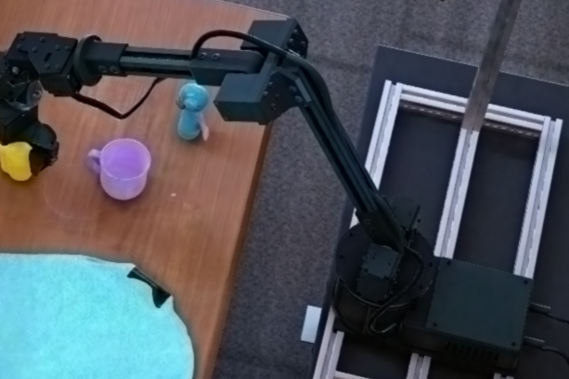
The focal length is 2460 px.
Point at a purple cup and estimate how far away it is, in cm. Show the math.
Pixel: (120, 176)
Endpoints: (108, 143), (141, 192)
Span in the image = √((141 − 108)² + (192 − 143)²) = 59 px
Actual span ≈ 6.1 cm
Depth = focal length × actual span / span in the image = 2460 × 6.1 / 59 = 254.3 cm
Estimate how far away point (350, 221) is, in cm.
257.0
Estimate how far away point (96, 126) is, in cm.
258.9
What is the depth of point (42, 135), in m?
2.466
